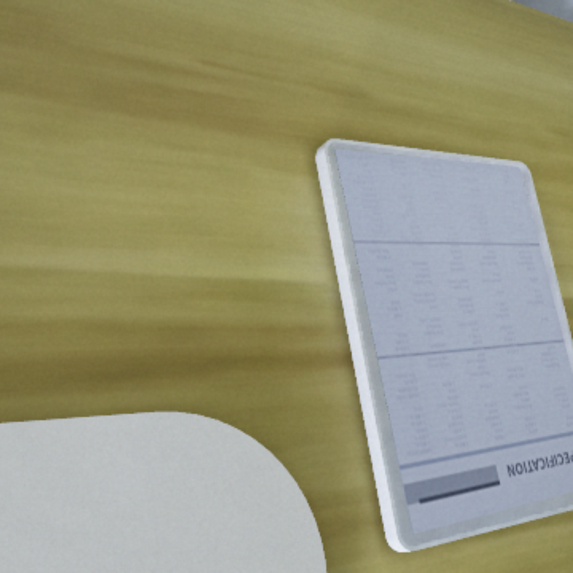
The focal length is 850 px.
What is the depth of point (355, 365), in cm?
43.7
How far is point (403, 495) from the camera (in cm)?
42.7
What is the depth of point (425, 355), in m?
0.461
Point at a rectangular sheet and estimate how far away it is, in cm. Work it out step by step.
Position in the image: (438, 307)
Edges: (433, 159), (506, 509)
Span in pixels = sqrt((506 - 433)^2 + (509 - 159)^2) = 358 px
Physical span ≈ 20.7 cm
Distance = focal length * physical span / span in pixels = 850 * 20.7 / 358 = 49.1 cm
